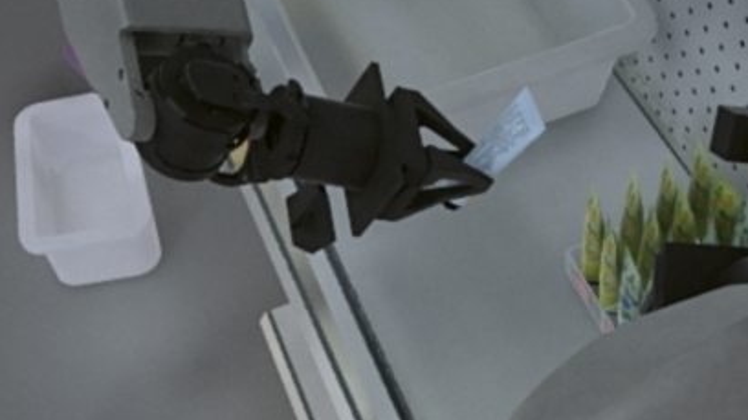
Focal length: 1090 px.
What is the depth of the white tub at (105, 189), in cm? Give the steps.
Actual span ≈ 41.4 cm
Edges: (61, 99), (97, 282)
Span in the image = √((97 - 61)² + (282 - 99)²) = 187 px
Distance from the camera = focal length × actual span / span in the image = 1090 × 41.4 / 187 = 241.3 cm
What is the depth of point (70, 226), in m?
2.347
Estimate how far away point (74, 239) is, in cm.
211.1
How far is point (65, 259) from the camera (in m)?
2.177
